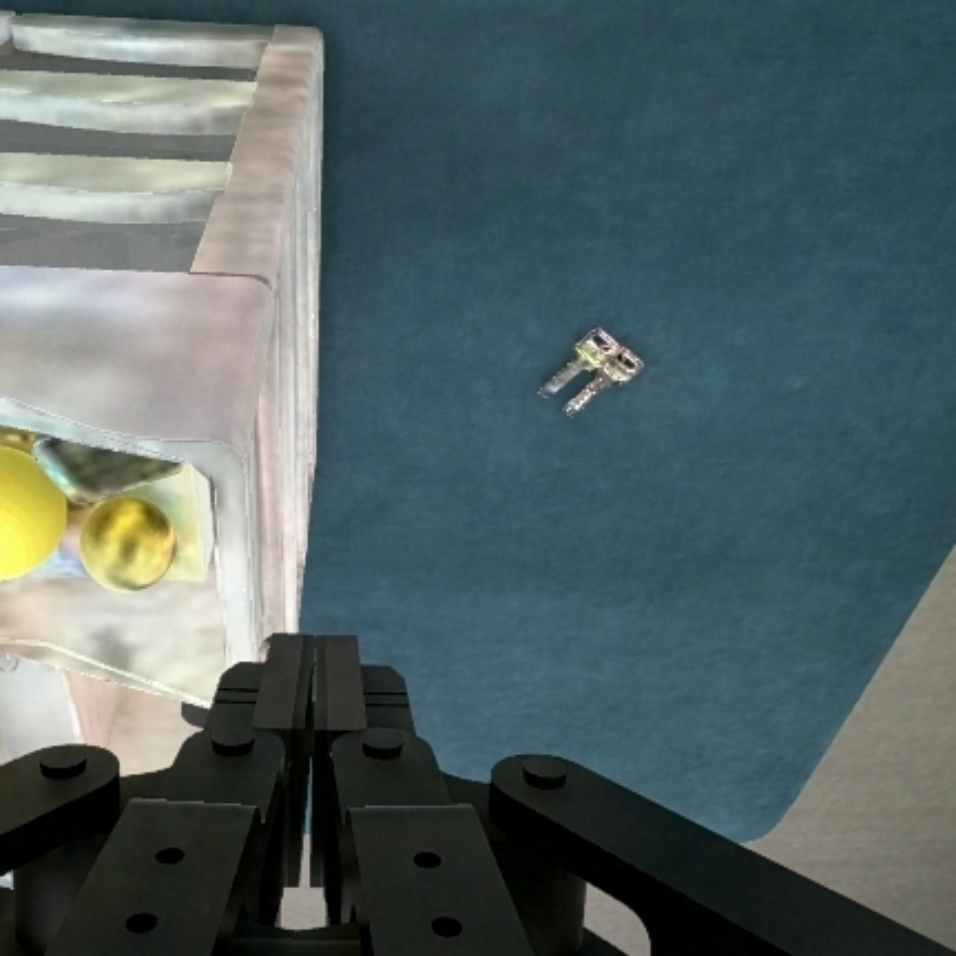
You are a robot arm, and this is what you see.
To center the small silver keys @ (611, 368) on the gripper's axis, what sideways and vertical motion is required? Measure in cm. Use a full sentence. Aligning the claw with the small silver keys @ (611, 368) in the gripper's frame takes 13.3 cm right and 2.4 cm up.
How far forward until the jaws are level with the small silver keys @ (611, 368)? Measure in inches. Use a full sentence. Ignoring sideways offset, the small silver keys @ (611, 368) is ahead of the fingertips along the gripper's pointing direction by 12.4 in.
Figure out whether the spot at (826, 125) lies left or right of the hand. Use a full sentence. Compared with the jaws, the spot at (826, 125) is off to the right.
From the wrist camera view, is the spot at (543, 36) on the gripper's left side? no
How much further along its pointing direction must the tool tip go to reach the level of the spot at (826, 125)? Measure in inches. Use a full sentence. The along-axis distance from the fingertips to the spot at (826, 125) works out to 10.3 in.
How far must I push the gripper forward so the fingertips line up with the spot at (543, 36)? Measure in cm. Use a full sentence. The remaining forward travel before the fingers are even with the spot at (543, 36) is 24.7 cm.
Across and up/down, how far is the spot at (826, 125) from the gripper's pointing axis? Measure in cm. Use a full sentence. The sideways and vertical offset from the gripper's axis to the spot at (826, 125) is 19.8 cm right and 12.5 cm up.
